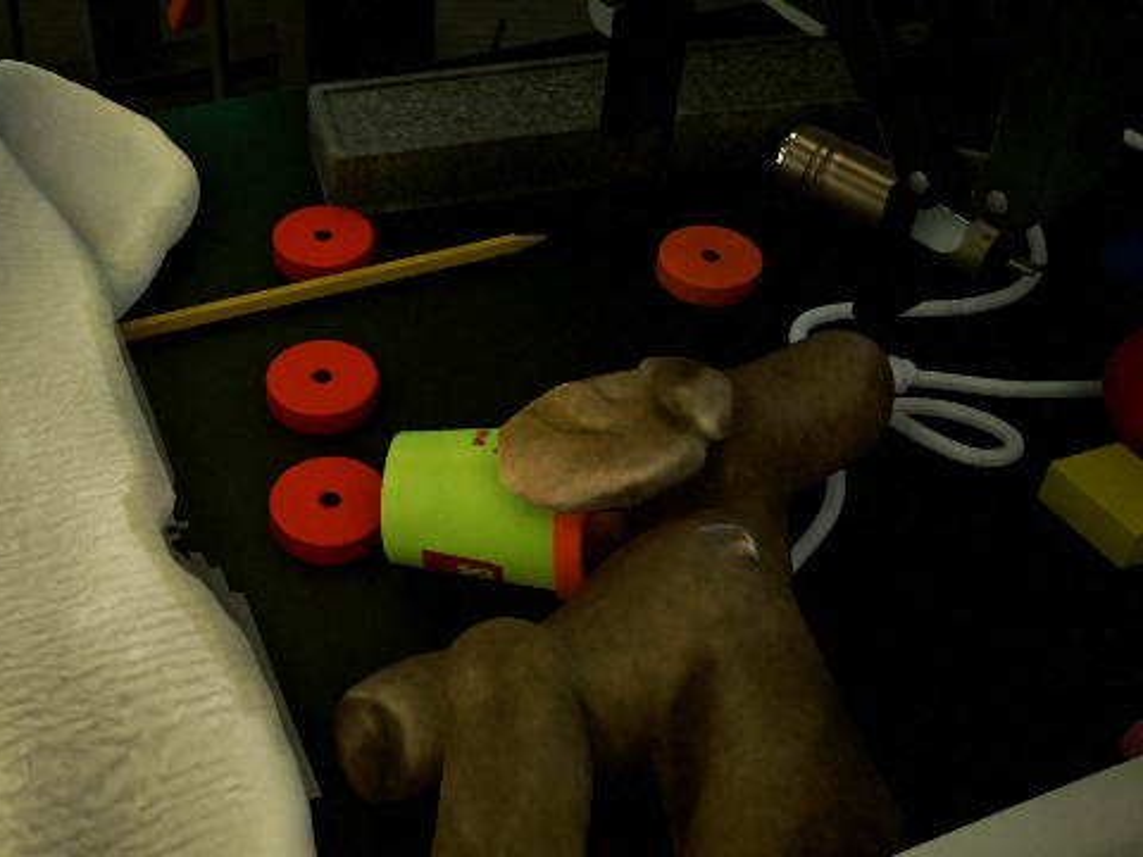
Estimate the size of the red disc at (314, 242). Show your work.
Physical size ≈ 3.7 cm
Edges: (274, 251), (373, 229)
Apparent size = √((373 - 274)² + (251 - 229)²) = 101 px
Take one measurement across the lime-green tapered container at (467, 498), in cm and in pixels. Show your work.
Physical size ≈ 4.0 cm
Edges: (467, 428), (467, 575)
Apparent size = 575 - 428 = 147 px
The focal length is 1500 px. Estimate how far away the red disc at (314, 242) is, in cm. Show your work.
Depth = focal length × physical size / apparent size = 1500 × 3.7 / 101 = 55.0 cm
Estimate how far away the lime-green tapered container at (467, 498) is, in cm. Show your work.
Depth = focal length × physical size / apparent size = 1500 × 4.0 / 147 = 40.8 cm
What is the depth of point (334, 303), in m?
0.514
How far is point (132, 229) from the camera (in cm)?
50.8
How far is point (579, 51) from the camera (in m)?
0.632
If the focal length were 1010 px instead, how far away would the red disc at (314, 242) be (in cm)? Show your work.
Depth = focal length × physical size / apparent size = 1010 × 3.7 / 101 = 37.0 cm
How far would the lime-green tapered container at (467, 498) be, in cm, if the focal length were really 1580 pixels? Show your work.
Depth = focal length × physical size / apparent size = 1580 × 4.0 / 147 = 43.0 cm
